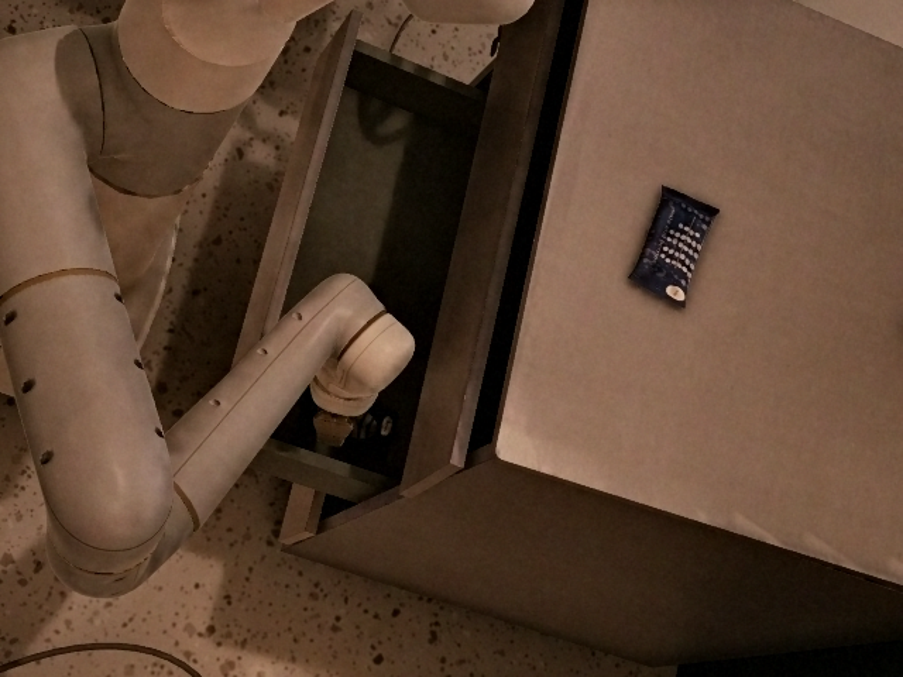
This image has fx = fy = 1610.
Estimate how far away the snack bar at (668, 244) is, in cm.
169.9
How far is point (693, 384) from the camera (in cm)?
161.4
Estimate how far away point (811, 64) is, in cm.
176.8
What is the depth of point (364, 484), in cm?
190.2
